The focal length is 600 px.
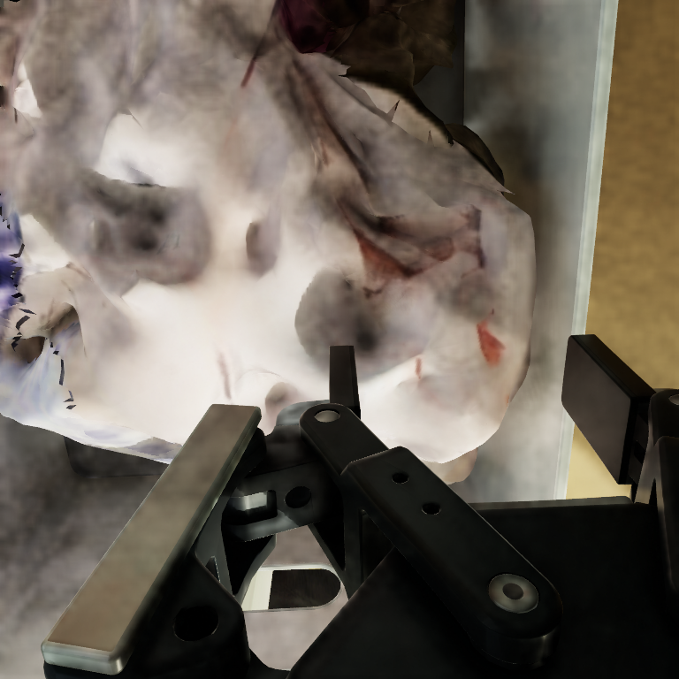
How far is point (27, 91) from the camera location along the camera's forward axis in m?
0.206

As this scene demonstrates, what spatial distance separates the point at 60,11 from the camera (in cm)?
20.4

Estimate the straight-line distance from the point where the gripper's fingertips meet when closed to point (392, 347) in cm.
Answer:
5.2

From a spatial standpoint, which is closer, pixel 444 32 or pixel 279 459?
pixel 279 459

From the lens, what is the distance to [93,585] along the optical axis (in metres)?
0.077

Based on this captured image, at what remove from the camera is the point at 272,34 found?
0.202m

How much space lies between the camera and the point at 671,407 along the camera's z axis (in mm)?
120

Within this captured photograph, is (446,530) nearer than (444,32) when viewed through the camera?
Yes

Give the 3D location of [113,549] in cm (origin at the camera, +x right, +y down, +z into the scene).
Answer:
(-3.2, 2.9, 8.4)

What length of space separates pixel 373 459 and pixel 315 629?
0.233m

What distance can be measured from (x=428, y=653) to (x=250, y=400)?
0.191 m

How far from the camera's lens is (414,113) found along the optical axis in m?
0.204

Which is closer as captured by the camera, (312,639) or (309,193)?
(309,193)

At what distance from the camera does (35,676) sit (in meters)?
0.281

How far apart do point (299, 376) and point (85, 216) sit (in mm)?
94

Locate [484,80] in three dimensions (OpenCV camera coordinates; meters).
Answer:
(0.070, -0.125, 0.290)

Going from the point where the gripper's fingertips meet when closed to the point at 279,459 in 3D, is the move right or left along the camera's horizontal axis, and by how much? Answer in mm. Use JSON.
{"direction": "left", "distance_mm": 46}

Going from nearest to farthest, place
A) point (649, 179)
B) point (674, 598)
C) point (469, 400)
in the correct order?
point (674, 598) < point (469, 400) < point (649, 179)

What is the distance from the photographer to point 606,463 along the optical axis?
0.142m

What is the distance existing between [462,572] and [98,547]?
333mm

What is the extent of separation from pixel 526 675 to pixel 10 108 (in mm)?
239

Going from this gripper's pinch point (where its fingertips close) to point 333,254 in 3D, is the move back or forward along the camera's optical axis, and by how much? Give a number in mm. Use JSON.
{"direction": "forward", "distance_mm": 34}

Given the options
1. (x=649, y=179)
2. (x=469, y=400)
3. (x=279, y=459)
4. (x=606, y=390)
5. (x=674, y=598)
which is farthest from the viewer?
(x=649, y=179)

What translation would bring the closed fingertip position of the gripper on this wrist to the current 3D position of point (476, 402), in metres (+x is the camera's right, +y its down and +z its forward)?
(0.016, 0.016, 0.046)

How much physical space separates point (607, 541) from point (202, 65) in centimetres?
17.6

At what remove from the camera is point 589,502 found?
99mm

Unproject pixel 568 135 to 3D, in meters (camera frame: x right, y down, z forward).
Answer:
(0.080, -0.071, 0.209)
